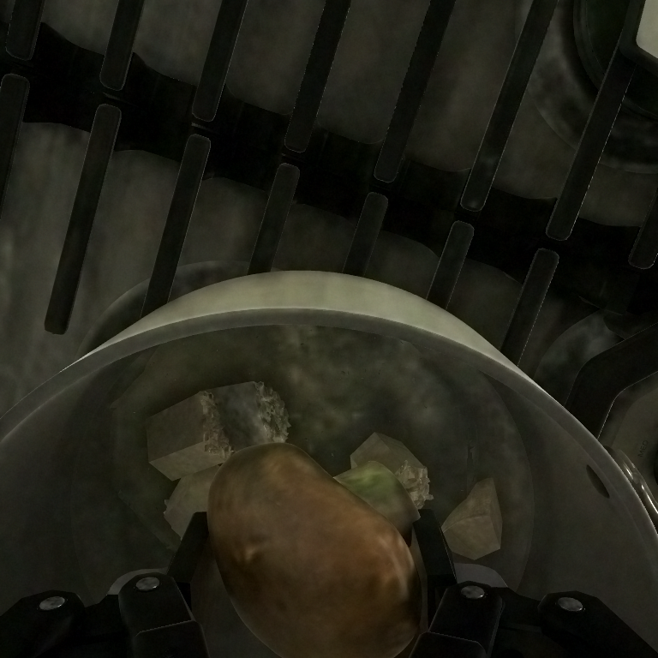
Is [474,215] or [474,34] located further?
[474,34]

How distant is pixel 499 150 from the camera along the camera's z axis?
0.253 m

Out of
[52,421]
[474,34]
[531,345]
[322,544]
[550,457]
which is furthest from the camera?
[531,345]

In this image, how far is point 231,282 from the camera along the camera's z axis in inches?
8.69

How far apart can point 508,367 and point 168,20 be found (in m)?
0.236

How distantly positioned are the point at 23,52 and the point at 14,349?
0.487 ft

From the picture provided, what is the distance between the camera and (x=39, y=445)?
0.730 feet

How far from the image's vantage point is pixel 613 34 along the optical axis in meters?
0.275

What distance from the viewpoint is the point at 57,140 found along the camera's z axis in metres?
0.315

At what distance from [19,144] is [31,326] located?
0.086 metres

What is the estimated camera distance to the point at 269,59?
1.013ft

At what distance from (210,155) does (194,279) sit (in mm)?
78

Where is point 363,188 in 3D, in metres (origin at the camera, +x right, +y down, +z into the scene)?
(0.014, -0.056, 0.273)

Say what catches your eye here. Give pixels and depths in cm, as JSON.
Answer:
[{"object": "hob grate", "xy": [361, 160], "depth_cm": 28.0}, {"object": "brown mushroom", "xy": [360, 583], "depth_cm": 14.8}]

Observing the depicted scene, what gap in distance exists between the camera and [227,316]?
0.154 meters

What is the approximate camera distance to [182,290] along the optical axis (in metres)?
0.323

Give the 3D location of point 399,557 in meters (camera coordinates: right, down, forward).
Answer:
(0.016, 0.051, 0.153)

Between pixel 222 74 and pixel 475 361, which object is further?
pixel 222 74
